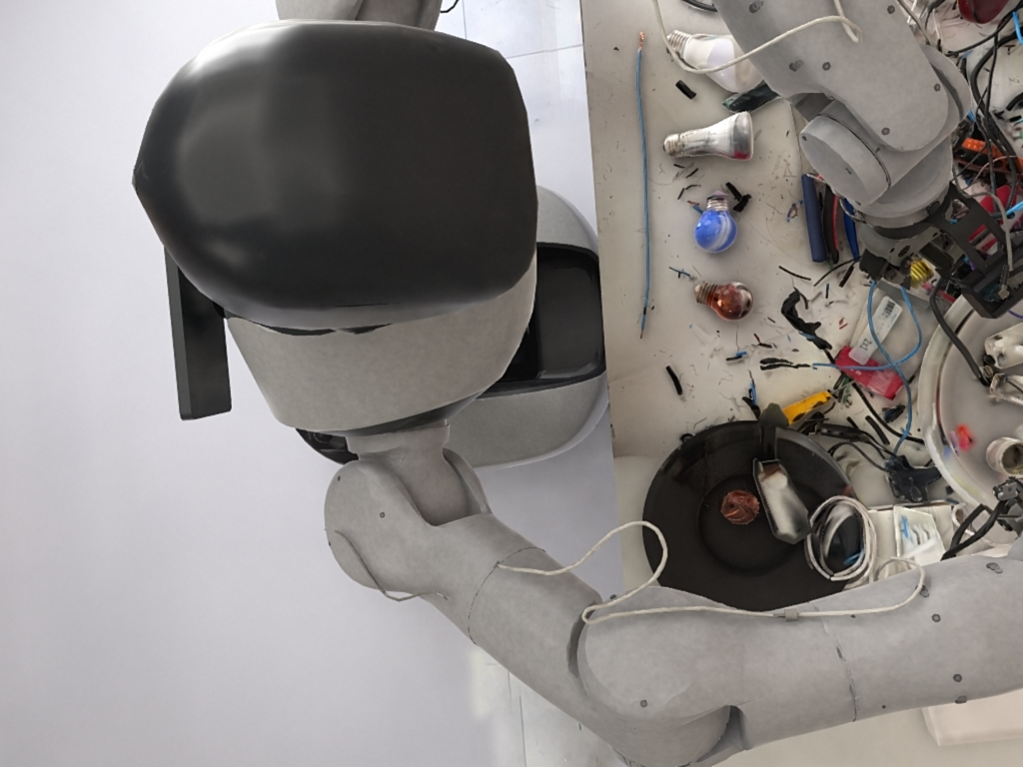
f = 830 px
Q: What's the blue light bulb seen at (714, 227)'s width? Round it.
A: Looks like 0.04 m.
Q: How long is the blue light bulb seen at (714, 227), as best you can tell? Round it.
A: It's 0.07 m long.
Q: Let me know the depth of the blue light bulb seen at (714, 227). Round it.
A: Estimated at 0.95 m.
